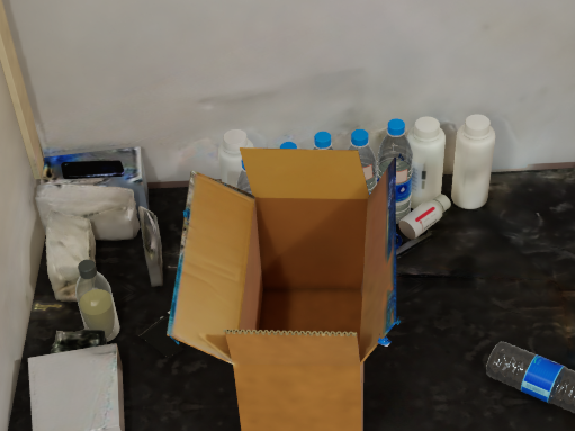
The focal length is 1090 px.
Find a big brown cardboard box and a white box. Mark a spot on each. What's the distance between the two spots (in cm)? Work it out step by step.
Big brown cardboard box: at (326, 250), depth ≈ 187.8 cm
White box: at (90, 396), depth ≈ 178.2 cm
Gap in the image plane ≈ 46.9 cm
Depth gap = 187.8 - 178.2 = 9.6 cm
Total distance = √(gap in the image plane² + depth gap²) = √(46.9² + 9.6²) = 47.9 cm
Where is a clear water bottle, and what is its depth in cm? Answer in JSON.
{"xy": [529, 366], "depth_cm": 171.0}
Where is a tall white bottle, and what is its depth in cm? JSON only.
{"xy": [469, 163], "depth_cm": 196.0}
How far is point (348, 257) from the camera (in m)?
1.884
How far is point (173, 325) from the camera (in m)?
1.567
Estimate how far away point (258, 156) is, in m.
1.766
